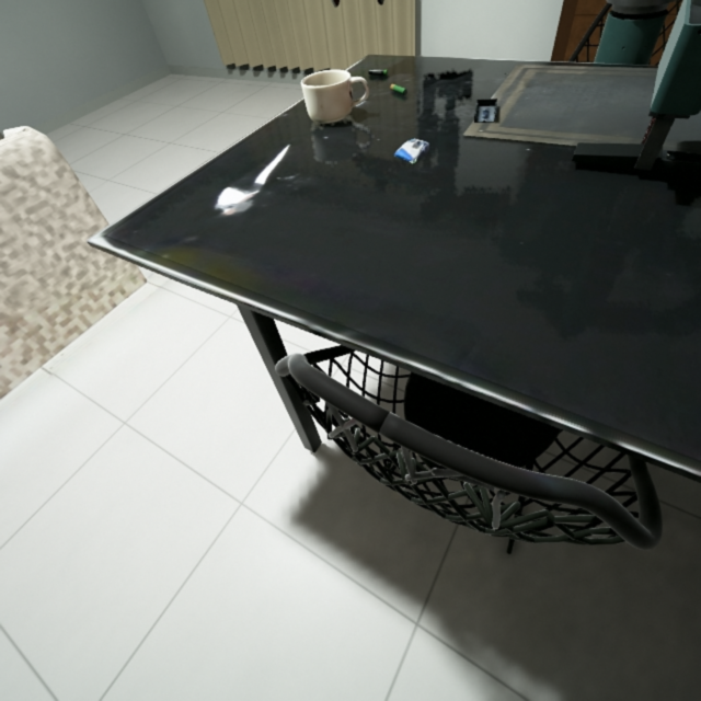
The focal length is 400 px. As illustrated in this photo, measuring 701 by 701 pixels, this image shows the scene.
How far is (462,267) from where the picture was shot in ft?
1.448

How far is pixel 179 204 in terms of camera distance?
613mm

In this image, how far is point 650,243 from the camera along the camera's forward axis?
0.429 meters

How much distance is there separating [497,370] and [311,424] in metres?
0.765

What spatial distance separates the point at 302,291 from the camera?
0.449 metres

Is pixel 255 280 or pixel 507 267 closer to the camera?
pixel 507 267

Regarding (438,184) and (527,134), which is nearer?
(438,184)

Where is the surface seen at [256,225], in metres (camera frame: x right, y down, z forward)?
(-0.128, -0.172, 0.548)

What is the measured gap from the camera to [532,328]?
0.376m

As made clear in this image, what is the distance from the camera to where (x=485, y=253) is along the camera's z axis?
452 mm

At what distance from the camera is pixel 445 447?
292 millimetres

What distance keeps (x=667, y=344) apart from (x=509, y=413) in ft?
1.210

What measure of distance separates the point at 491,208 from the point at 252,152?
1.414 ft

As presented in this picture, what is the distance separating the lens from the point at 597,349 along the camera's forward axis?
352mm

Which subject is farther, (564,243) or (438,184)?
(438,184)

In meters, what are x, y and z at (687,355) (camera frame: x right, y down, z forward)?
(0.284, 0.004, 0.337)

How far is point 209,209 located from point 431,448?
488mm
